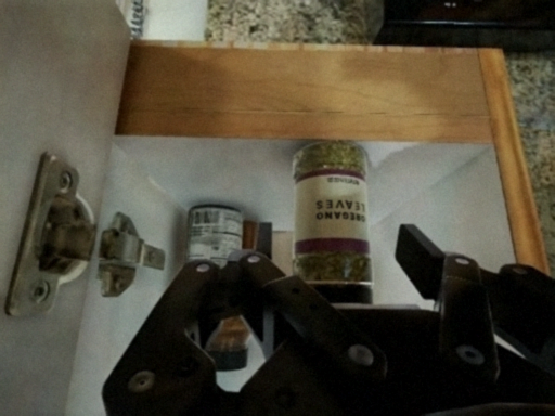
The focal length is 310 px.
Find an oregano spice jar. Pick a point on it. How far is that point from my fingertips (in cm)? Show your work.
Where the fingertips would meet: at (332, 233), depth: about 17.2 cm
Oregano spice jar: at (331, 219), depth: about 16.4 cm
Ahead = object depth - fingertip depth = 16.4 - 17.2 = -0.8 cm
Right of the fingertips: about -0.3 cm
Down from the fingertips: about -0.8 cm
Total distance = sqrt(ahead^2 + right^2 + down^2) = sqrt((-0.8)^2 + (-0.3)^2 + (-0.8)^2) = 1.2 cm
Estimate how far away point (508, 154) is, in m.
0.176
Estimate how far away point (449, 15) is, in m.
0.461
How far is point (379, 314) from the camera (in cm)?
9.5
